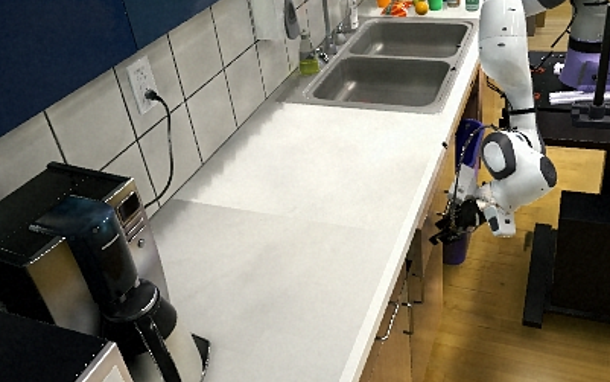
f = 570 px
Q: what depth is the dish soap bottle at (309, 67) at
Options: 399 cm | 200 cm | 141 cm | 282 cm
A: 200 cm
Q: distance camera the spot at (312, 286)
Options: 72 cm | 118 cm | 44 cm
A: 118 cm
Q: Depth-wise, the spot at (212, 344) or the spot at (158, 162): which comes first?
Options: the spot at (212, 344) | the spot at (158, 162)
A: the spot at (212, 344)
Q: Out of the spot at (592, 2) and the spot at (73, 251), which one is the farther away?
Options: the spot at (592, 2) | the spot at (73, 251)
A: the spot at (592, 2)
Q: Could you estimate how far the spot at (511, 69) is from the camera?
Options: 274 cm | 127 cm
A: 127 cm
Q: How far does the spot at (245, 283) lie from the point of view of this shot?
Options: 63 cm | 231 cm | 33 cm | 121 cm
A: 121 cm
